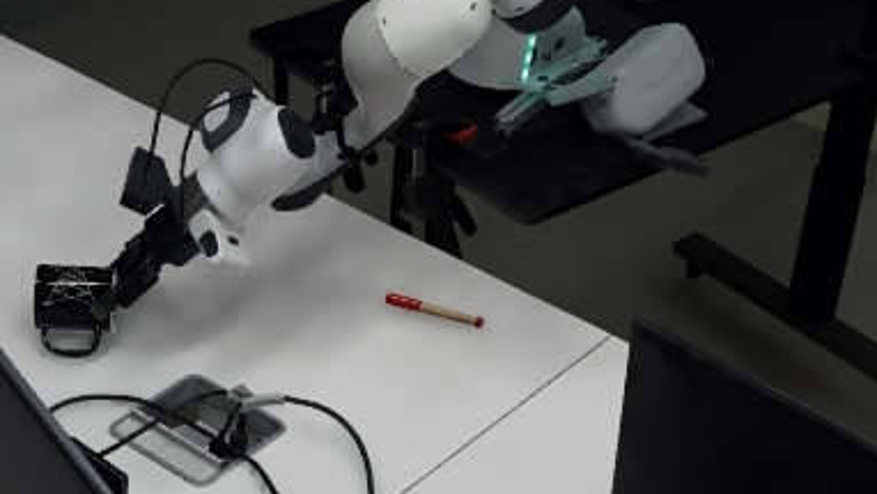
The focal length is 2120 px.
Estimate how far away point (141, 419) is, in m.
2.52
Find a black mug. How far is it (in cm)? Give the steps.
Position in the image: (67, 309)
Endpoints: (74, 267), (74, 358)
Size in the image = 358 − 267 = 91 px
True size ≈ 11.5 cm
Depth = focal length × true size / size in the image = 2120 × 11.5 / 91 = 267.9 cm
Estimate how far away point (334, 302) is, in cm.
274.3
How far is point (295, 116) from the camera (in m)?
2.54
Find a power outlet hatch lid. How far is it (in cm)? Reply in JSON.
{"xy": [196, 465], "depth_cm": 247.0}
